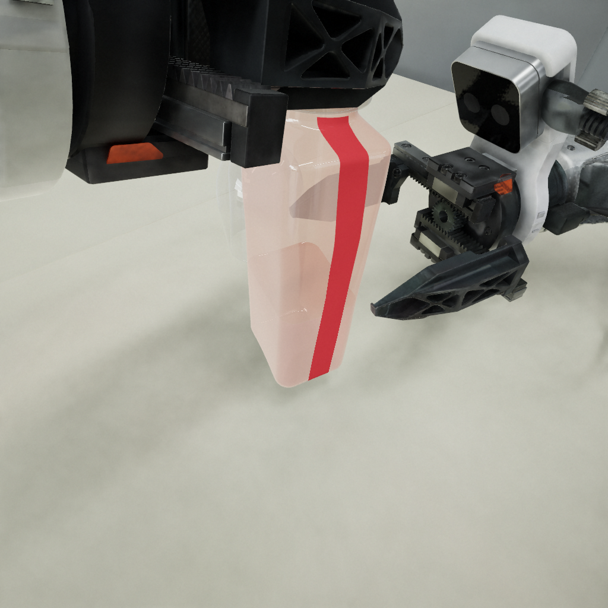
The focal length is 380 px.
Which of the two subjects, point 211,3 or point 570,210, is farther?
point 570,210

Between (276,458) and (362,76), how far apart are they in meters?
0.18

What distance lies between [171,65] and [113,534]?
0.20m

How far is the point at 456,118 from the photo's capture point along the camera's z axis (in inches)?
23.57

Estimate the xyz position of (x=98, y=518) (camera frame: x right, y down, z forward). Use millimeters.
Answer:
(-98, 102, 182)

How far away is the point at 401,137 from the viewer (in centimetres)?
53.1

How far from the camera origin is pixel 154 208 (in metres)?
0.37

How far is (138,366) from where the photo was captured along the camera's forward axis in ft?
0.80

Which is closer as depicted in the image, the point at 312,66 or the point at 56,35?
the point at 56,35

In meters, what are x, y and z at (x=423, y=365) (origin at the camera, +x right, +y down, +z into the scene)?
(0.081, 0.042, 0.259)

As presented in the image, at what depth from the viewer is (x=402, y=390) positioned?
244mm

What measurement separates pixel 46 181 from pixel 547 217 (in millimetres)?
242

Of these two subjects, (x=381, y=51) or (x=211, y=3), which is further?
(x=381, y=51)

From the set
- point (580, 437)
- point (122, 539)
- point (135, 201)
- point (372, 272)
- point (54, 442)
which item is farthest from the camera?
point (135, 201)

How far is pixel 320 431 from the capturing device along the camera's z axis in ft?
0.72

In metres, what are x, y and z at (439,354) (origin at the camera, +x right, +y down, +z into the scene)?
(0.094, 0.036, 0.266)

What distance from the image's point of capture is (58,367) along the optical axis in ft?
0.78

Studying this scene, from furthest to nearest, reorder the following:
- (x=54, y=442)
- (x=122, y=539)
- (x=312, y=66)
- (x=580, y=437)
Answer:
(x=580, y=437) > (x=54, y=442) > (x=122, y=539) > (x=312, y=66)

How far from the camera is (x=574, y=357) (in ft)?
0.90

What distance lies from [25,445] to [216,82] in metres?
0.22

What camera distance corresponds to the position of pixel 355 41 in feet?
0.31

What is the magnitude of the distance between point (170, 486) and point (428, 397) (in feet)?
0.52

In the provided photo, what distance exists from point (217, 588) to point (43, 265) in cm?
26.6
